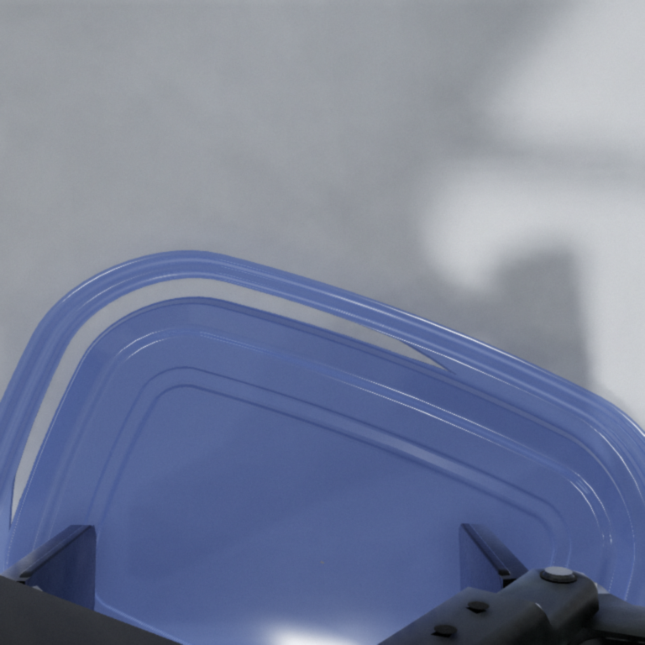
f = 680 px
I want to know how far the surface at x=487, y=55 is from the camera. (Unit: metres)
That's 0.168 m.
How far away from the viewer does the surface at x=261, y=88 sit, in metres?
It's roughly 0.167 m from the lens.
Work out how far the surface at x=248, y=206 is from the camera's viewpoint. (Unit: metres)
Maybe 0.166 m.
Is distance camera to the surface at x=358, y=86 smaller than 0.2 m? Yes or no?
yes
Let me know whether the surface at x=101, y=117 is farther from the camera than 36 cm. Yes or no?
no
